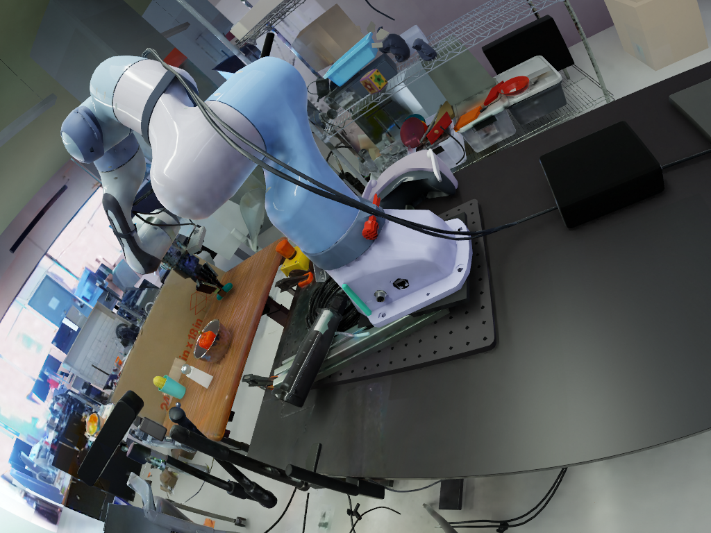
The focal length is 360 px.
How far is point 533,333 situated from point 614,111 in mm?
472

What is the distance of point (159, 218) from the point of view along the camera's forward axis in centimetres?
82.7

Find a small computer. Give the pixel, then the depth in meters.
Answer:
(573, 175), 0.454 meters

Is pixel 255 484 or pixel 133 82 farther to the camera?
pixel 255 484

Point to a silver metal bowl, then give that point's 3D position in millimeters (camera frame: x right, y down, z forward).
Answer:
[216, 353], at (-339, 213, 827)

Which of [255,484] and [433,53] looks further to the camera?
[433,53]

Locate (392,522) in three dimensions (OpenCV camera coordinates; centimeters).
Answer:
(12.8, 88.4, 103.1)

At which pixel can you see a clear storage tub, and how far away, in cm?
(497,122), 158.2 cm

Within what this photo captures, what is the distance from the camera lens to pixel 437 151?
1738 millimetres

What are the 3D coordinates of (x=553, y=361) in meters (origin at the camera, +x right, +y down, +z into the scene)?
(0.235, 0.114, 0.379)

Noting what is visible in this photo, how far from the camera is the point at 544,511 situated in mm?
758

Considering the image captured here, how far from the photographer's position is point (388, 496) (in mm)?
1113

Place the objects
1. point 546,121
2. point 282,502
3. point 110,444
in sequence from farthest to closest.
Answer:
1. point 546,121
2. point 282,502
3. point 110,444

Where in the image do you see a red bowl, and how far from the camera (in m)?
(505, 86), 1.599 m

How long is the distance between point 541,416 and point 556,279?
0.618 feet

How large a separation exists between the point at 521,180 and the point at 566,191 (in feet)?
0.52

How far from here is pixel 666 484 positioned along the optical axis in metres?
0.57

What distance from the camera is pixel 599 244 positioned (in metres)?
0.42

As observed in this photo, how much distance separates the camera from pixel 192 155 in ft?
1.16

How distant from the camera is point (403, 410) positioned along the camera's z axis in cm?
48.2

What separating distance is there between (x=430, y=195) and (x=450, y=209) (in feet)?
0.28

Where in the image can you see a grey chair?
(164, 520)
